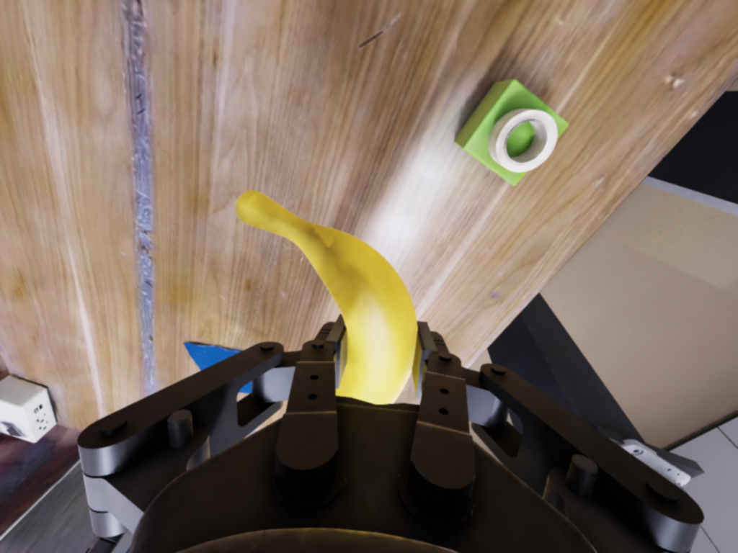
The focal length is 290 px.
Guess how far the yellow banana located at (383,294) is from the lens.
117 mm

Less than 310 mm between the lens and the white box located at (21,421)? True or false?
false

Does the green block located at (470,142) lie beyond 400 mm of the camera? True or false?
false

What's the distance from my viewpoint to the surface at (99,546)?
122 mm

